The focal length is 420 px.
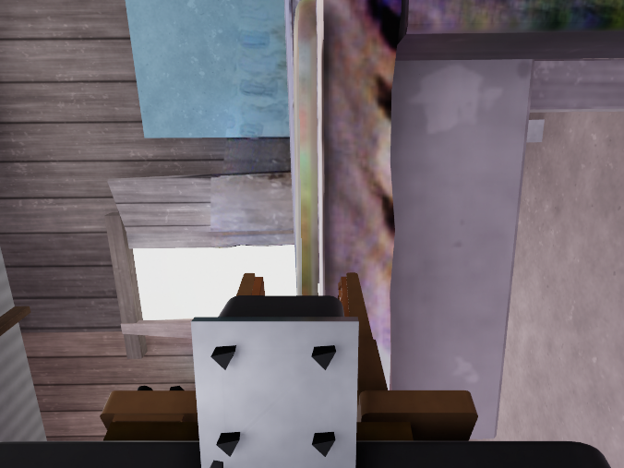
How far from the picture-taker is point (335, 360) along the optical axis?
0.068 metres

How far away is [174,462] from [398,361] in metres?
0.208

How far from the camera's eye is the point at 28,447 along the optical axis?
86 millimetres

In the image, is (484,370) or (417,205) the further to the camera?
(484,370)

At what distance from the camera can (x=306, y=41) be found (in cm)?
14.5

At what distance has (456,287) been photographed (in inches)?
10.21

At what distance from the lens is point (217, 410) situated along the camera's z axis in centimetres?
7.0

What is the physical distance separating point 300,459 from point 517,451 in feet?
0.151

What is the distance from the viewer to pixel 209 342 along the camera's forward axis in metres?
0.068

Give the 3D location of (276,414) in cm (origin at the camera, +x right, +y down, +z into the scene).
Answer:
(-0.6, 3.1, 7.0)

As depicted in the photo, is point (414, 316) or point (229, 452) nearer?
point (229, 452)

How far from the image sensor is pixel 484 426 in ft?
0.915

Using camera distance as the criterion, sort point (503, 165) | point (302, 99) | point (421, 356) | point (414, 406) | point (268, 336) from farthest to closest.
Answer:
point (421, 356), point (503, 165), point (302, 99), point (414, 406), point (268, 336)

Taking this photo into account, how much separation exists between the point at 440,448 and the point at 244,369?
4.7 centimetres

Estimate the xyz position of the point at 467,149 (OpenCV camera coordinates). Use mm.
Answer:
(91, -49, 243)

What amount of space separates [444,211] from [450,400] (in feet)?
0.552

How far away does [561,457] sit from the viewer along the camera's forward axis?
82 millimetres

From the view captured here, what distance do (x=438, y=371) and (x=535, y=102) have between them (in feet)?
1.633

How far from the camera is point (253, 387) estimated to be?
69 millimetres

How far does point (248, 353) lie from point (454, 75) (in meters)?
0.218

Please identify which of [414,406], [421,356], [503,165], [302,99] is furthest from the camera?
[421,356]

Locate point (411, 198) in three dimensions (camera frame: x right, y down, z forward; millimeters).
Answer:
(59, -21, 249)

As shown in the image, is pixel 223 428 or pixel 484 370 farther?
pixel 484 370
